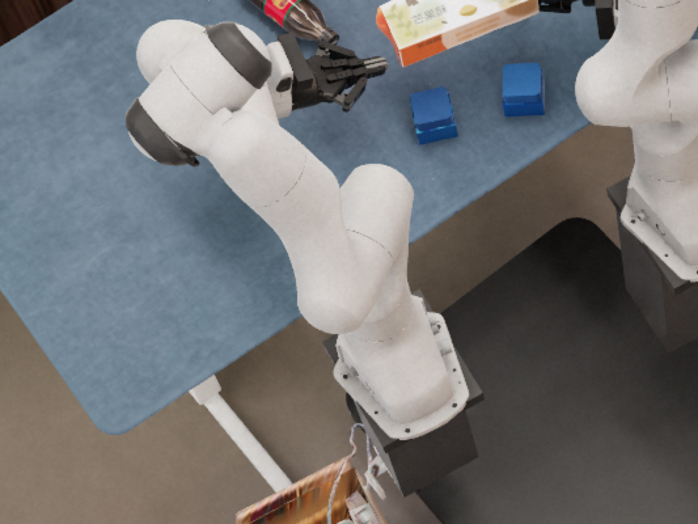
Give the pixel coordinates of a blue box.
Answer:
(517, 76)

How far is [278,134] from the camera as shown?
327.9cm

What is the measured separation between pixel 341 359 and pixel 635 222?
0.499 meters

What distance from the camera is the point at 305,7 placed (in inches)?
157.51

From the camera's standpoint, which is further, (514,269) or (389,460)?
(514,269)

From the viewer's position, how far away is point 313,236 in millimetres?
3347

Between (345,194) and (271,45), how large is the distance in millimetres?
406

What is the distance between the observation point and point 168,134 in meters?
3.281

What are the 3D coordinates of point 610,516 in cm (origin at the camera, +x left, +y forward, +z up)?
(-44.4, 418.5, -43.2)

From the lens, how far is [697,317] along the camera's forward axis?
4.029m

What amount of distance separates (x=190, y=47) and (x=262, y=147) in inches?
6.81

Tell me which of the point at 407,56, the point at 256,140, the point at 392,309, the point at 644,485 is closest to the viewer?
the point at 256,140

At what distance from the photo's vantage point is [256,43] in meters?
3.284

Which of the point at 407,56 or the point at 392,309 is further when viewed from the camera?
the point at 407,56

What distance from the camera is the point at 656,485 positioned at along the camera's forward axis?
4198 millimetres

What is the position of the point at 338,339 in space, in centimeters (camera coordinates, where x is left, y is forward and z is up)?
(1.6, 367.4, -11.6)

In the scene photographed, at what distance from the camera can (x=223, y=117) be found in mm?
3277

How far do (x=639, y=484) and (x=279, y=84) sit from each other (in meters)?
0.993
